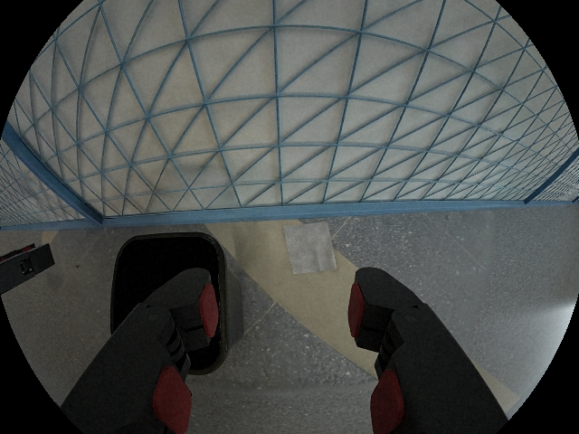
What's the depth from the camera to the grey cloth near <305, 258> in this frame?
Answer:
about 52.1 cm
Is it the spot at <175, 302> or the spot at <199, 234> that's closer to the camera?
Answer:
the spot at <175, 302>
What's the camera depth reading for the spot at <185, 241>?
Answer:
about 31.0 cm
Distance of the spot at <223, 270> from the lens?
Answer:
about 27.4 cm
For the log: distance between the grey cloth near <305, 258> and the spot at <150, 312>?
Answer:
about 45.4 cm
